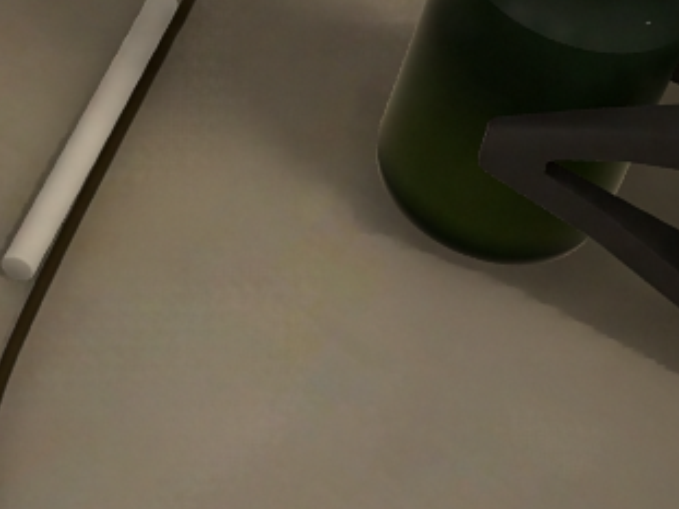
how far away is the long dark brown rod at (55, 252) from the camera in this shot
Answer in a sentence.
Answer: Judging by eye, the long dark brown rod at (55, 252) is 0.600 m from the camera.
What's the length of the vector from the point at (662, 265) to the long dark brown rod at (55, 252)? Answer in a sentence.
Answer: From the point at (662, 265) to the long dark brown rod at (55, 252) it is 0.141 m.
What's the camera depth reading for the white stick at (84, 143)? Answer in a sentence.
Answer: In camera coordinates, the white stick at (84, 143) has a depth of 0.619 m.
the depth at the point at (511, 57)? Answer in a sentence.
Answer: The point at (511, 57) sits 0.585 m from the camera.
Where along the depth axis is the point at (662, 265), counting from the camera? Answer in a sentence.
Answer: The camera is separated from the point at (662, 265) by 0.606 m.
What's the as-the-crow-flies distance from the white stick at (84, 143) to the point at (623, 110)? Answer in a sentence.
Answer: The distance from the white stick at (84, 143) to the point at (623, 110) is 0.129 m.
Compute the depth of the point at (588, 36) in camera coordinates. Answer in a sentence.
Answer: The image puts the point at (588, 36) at a depth of 0.577 m.
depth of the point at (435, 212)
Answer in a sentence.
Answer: The point at (435, 212) is at a depth of 0.625 m.
